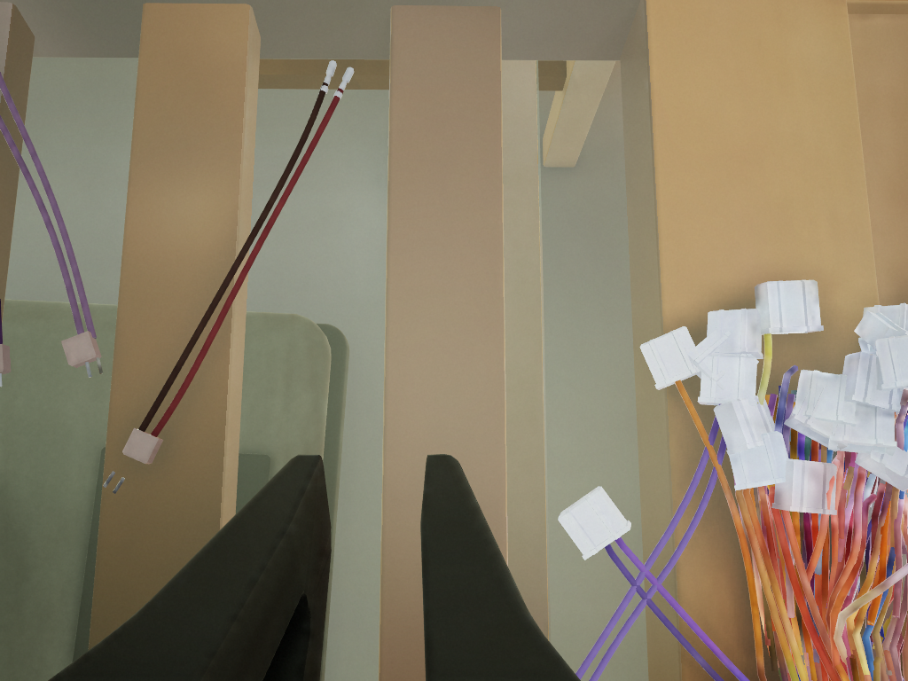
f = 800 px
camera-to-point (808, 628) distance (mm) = 139
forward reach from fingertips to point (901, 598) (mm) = 23
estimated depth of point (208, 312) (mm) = 156
